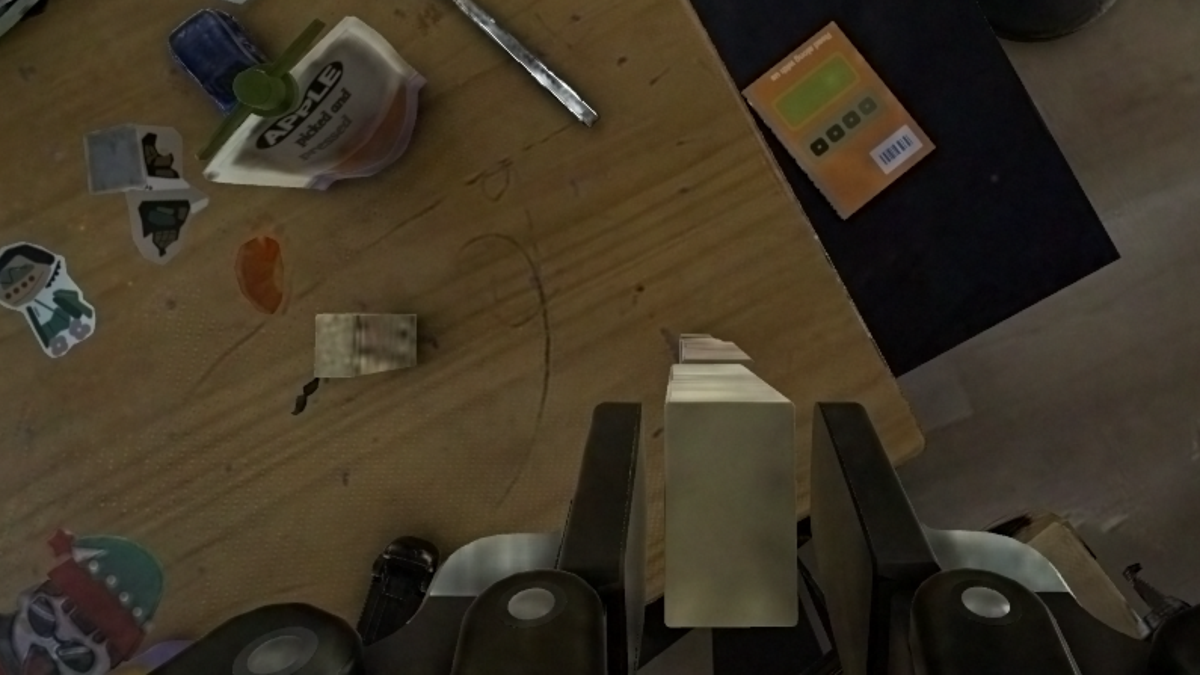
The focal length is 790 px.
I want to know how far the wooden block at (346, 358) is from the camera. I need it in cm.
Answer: 31.4 centimeters.
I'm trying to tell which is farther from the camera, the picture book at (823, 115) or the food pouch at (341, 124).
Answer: The picture book.
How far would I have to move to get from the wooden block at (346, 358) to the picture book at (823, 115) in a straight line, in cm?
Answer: 71.7 centimeters.
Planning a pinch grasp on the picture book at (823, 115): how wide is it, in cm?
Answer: 19.4 centimeters.
